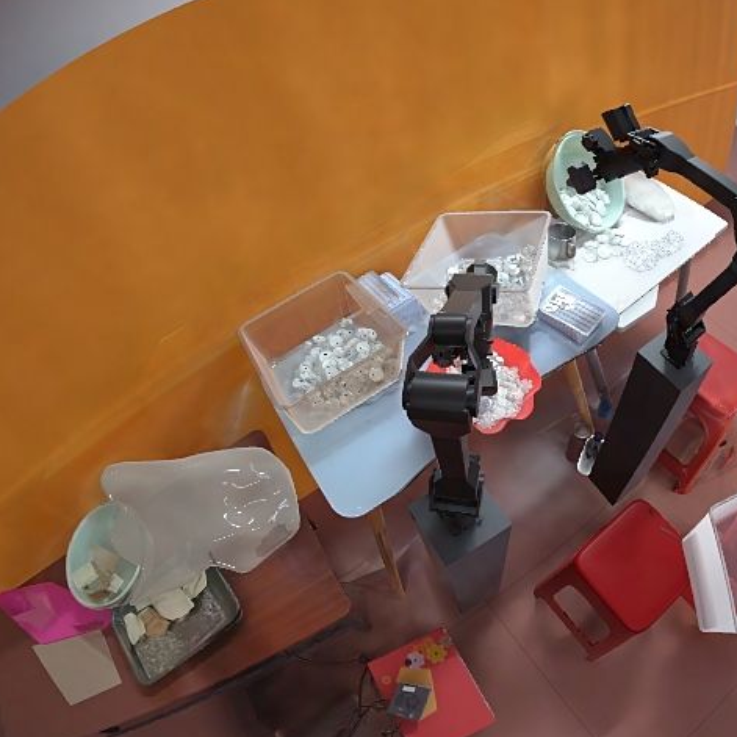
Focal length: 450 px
The real width of the clear plastic bin at (x=316, y=338) is roughly 30.2 cm.
The estimated depth of the large translucent plastic bag at (x=155, y=528) from the camera is 95.7 cm.
Seen from the camera, the clear plastic bin at (x=316, y=338) lies at a depth of 109.3 cm.
The distance between the lens and the clear bin at (x=734, y=567) is 77.2 cm.
